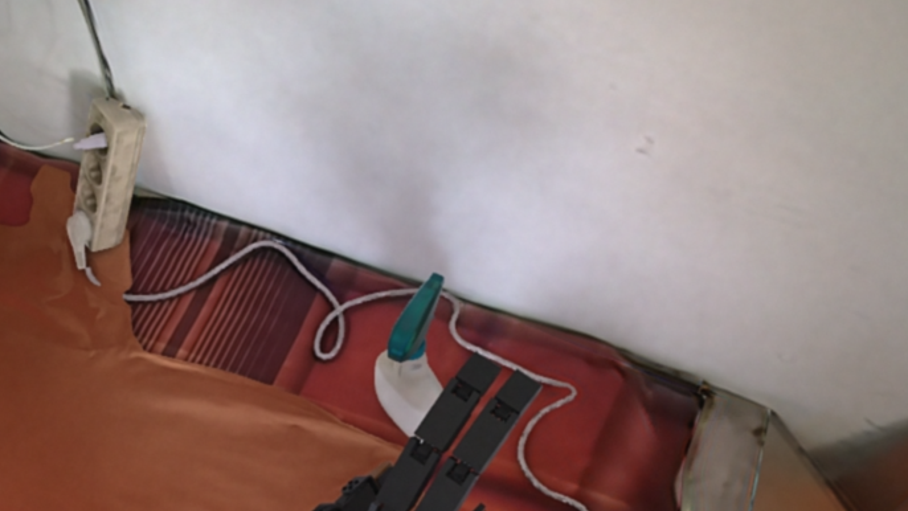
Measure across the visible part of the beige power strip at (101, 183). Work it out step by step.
Physical size ≈ 6.7 cm
Edge pixels: (78, 179), (133, 190)
Size in pixels = √((133 - 78)² + (190 - 179)²) = 56 px
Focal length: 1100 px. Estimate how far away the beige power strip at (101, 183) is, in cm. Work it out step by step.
Distance from the camera = focal length × physical size / size in pixels = 1100 × 6.7 / 56 = 131.6 cm
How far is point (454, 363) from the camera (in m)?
1.312
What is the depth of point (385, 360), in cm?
119.1
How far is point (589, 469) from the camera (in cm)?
125.2
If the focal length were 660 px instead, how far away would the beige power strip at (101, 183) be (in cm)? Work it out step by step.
Distance from the camera = focal length × physical size / size in pixels = 660 × 6.7 / 56 = 79.0 cm
